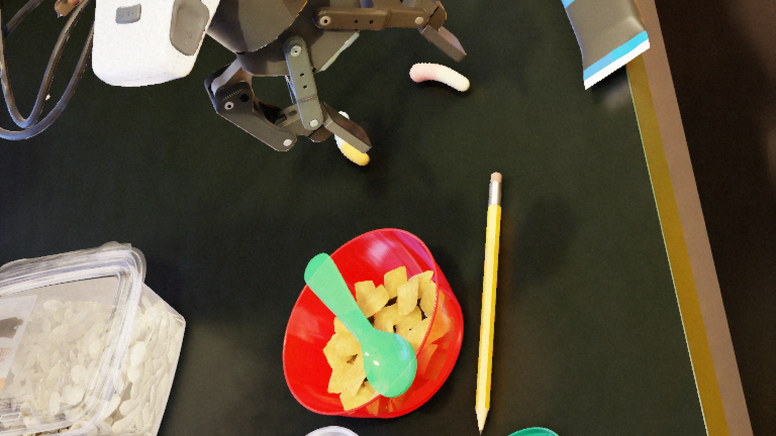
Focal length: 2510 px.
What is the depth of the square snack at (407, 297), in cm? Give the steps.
Physical size ≈ 2.0 cm
Edges: (407, 282), (407, 314)
Size in the image = 314 - 282 = 32 px
Distance = focal length · physical size / size in the image = 2510 · 2.0 / 32 = 156.9 cm
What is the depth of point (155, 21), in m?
1.313
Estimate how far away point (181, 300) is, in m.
1.716
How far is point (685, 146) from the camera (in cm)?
161.4
